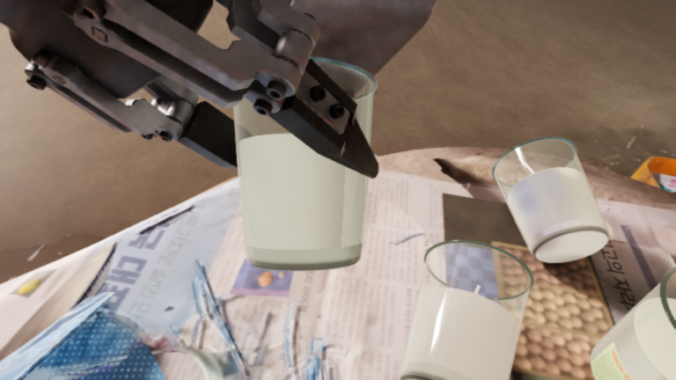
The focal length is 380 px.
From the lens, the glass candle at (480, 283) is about 8.4 inches away.
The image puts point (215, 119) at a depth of 7.1 inches.
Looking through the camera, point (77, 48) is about 4.8 inches away.
